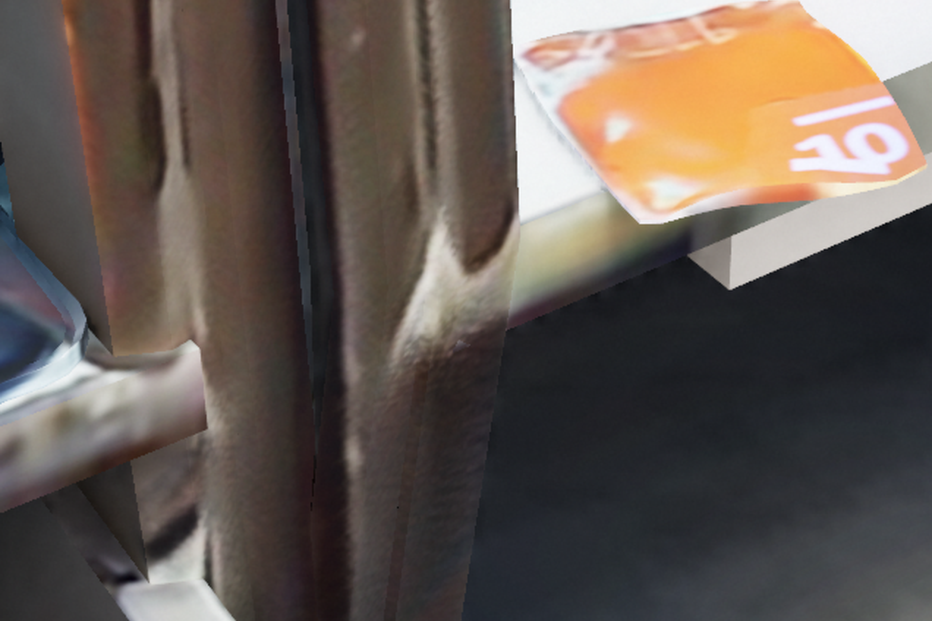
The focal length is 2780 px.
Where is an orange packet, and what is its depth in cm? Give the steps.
Pixel: (730, 142)
Opposite edges: (558, 133), (883, 84)
Size in pixels = sqrt((883 - 558)^2 + (133 - 84)^2) = 329 px
Actual size: about 7.2 cm
Depth = focal length * actual size / size in pixels = 2780 * 7.2 / 329 = 60.8 cm
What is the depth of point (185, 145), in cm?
51.0
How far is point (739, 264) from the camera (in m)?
0.669
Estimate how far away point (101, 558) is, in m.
0.577
